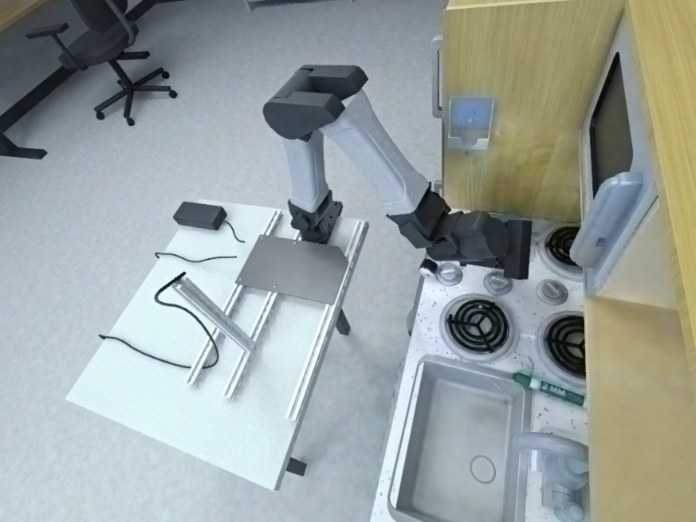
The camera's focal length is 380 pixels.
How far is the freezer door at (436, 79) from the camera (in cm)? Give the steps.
Actual span ≈ 16.2 cm
Opposite edges: (436, 35), (436, 117)
Span in pixels = 117 − 35 = 82 px
Depth = focal length × actual span / span in pixels = 380 × 16.2 / 82 = 75.1 cm
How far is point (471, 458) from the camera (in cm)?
64.7
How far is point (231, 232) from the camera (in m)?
0.935
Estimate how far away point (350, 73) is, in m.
0.486
